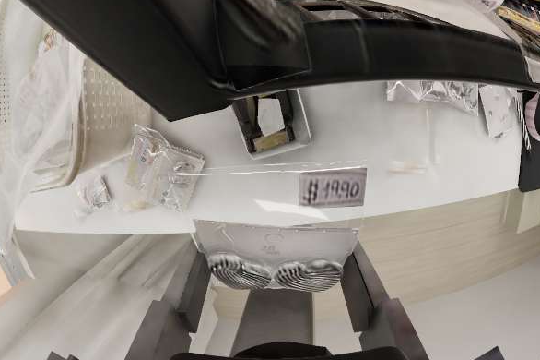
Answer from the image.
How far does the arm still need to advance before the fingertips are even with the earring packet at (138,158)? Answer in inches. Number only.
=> 4.4
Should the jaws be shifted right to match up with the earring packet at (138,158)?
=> no
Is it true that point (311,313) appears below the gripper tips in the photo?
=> yes
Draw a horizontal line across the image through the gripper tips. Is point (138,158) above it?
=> yes
